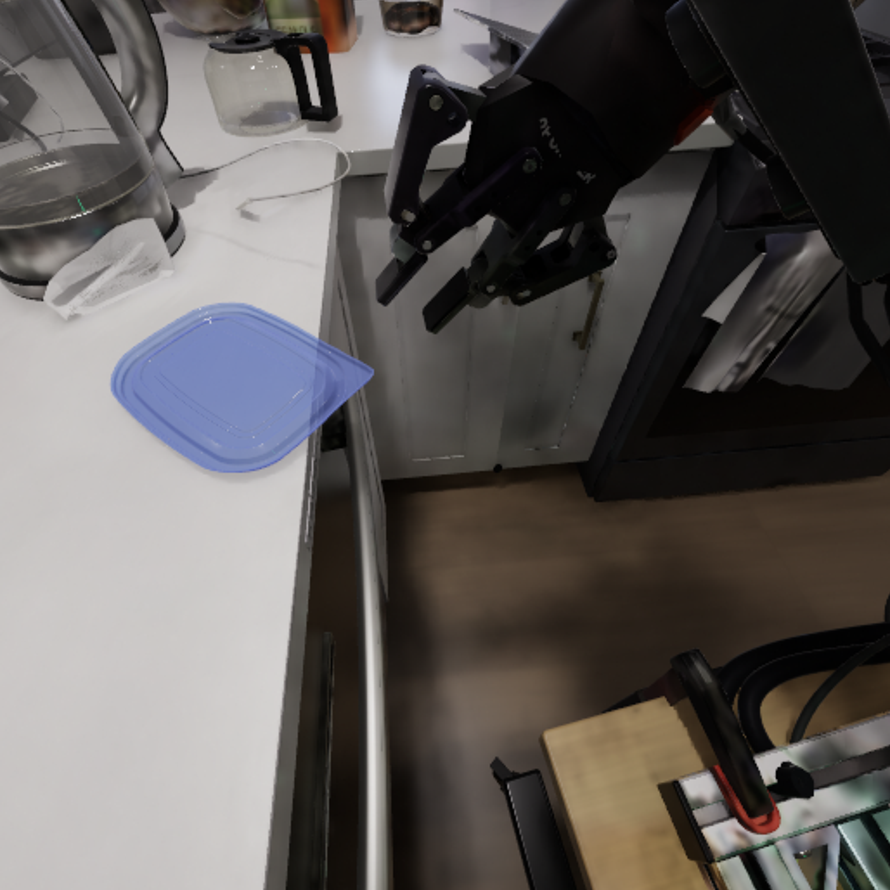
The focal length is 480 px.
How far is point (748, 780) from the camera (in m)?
0.279
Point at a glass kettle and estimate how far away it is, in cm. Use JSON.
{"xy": [45, 123], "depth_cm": 32.7}
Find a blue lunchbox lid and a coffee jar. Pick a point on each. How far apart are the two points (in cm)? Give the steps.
Blue lunchbox lid: at (231, 418), depth ≈ 29.8 cm
Coffee jar: at (260, 68), depth ≈ 56.1 cm
Gap in the image plane ≈ 40.4 cm
Depth gap = 56.1 - 29.8 = 26.3 cm
Distance = √(gap in the image plane² + depth gap²) = √(40.4² + 26.3²) = 48.2 cm
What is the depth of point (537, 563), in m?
1.158
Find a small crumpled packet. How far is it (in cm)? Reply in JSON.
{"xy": [146, 251], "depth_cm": 40.8}
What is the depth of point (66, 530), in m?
0.260
